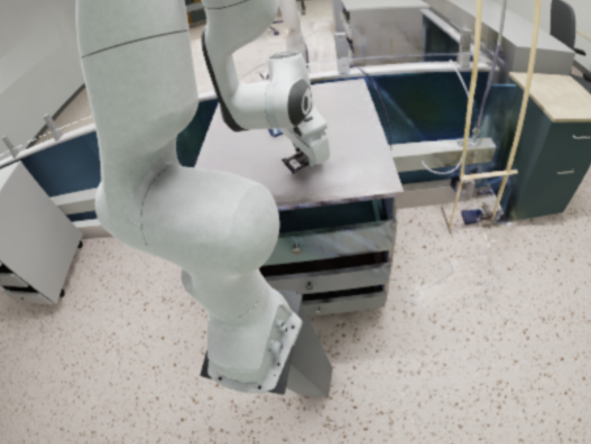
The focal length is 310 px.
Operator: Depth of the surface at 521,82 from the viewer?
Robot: about 111.0 centimeters
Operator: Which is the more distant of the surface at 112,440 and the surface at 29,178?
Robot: the surface at 29,178
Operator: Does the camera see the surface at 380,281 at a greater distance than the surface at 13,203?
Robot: nope
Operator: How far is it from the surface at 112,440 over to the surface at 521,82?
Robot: about 274.9 centimeters
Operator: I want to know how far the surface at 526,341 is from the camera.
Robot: about 111.9 centimeters
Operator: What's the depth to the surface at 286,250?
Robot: about 92.4 centimeters
